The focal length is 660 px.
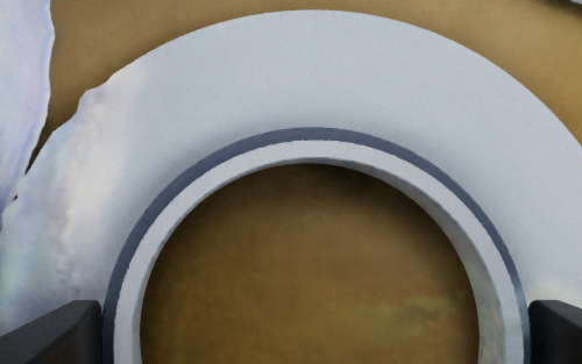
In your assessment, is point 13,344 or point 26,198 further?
point 26,198

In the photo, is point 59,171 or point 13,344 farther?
point 59,171

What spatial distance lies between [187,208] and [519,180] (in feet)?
0.187

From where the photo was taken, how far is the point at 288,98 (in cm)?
11.6

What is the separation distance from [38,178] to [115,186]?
1.3 centimetres

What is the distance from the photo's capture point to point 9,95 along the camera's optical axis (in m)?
0.116

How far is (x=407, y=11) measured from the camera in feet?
0.409

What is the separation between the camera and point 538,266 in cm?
11.5

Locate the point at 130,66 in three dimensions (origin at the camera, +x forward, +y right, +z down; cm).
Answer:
(11.4, -2.8, -2.0)

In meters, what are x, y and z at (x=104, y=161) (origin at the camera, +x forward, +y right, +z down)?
(0.112, -0.032, -0.004)

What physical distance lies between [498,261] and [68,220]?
7.0cm

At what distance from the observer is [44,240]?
11.0cm

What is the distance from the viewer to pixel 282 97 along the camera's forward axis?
0.116 metres

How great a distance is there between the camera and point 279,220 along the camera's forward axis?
0.390 ft

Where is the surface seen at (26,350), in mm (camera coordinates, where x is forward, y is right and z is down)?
(79, -32, 21)

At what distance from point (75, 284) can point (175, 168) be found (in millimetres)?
26

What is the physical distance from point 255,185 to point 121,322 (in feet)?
0.116

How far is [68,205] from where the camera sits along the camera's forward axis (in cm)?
11.1

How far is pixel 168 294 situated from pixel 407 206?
0.046 metres

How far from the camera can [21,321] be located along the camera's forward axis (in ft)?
0.355
